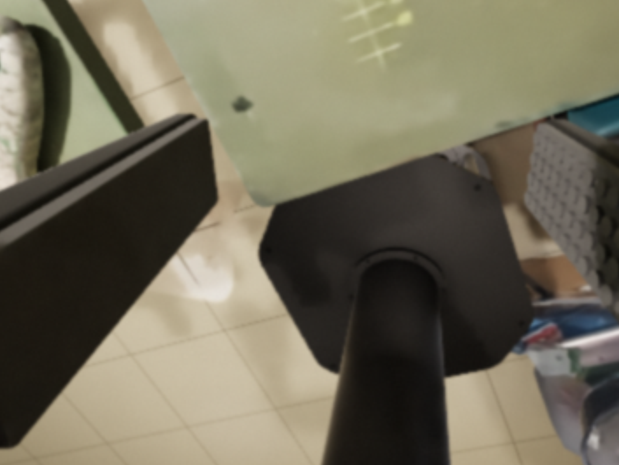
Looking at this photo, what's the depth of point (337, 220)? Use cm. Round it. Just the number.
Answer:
78
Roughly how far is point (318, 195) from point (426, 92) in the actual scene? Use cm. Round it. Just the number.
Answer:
57
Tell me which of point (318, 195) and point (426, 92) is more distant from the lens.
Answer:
point (318, 195)
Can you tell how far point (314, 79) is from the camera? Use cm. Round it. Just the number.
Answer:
21
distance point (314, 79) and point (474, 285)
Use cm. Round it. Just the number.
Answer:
68
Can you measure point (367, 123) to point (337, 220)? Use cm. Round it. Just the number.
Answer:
57
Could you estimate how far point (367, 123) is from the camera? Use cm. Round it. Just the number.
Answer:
21
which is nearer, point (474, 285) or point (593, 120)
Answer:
point (593, 120)
